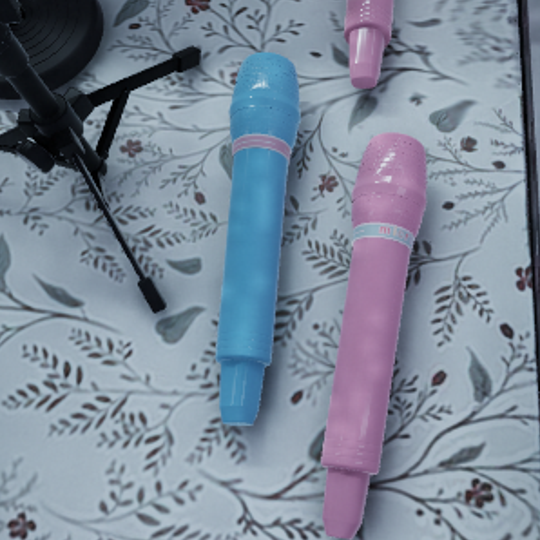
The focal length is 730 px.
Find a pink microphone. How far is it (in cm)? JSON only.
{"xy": [368, 339], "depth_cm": 40.5}
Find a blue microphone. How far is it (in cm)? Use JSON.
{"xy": [260, 183], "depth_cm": 44.2}
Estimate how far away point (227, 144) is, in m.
0.496
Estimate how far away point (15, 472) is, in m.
0.427
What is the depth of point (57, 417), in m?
0.437
